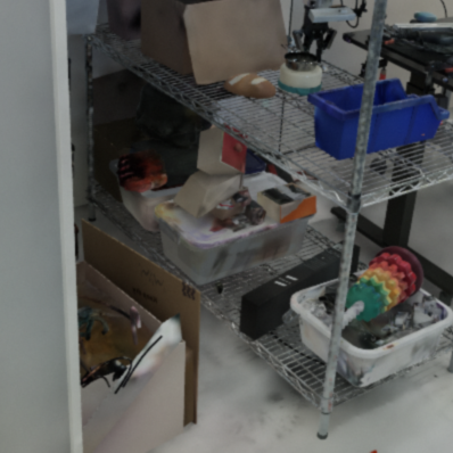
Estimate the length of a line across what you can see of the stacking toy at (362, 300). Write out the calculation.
Physical span ≈ 9.8 cm
Opposite edges: (351, 286), (376, 316)
Span in pixels = √((376 - 351)² + (316 - 286)²) = 39 px
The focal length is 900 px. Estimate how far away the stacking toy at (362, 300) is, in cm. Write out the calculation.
Distance from the camera = focal length · physical span / span in pixels = 900 · 9.8 / 39 = 226.2 cm
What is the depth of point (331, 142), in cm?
216.7
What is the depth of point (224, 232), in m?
2.669
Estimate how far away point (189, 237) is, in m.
2.616
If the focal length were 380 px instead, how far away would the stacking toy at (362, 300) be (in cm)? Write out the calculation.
Distance from the camera = focal length · physical span / span in pixels = 380 · 9.8 / 39 = 95.5 cm
